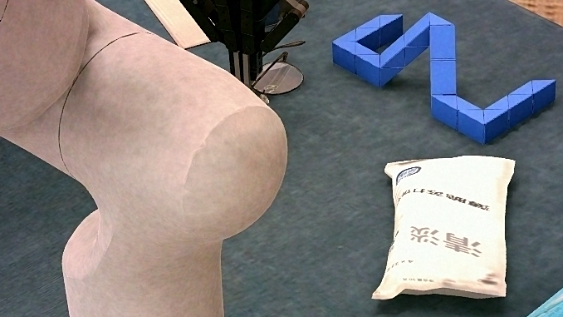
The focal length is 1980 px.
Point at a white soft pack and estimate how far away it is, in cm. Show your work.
Pixel: (453, 249)
Endpoints: (394, 225), (504, 233)
Apparent span = sqrt((504 - 394)^2 + (233 - 225)^2) = 110 px
Actual span: about 9.6 cm
Depth = focal length * actual span / apparent span = 1980 * 9.6 / 110 = 172.8 cm
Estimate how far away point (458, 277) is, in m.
1.661
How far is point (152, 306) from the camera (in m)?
1.351
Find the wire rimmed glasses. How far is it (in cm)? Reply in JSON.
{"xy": [279, 77], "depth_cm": 194.6}
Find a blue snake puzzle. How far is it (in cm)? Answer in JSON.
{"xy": [443, 52], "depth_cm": 187.7}
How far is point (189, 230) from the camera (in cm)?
124.9
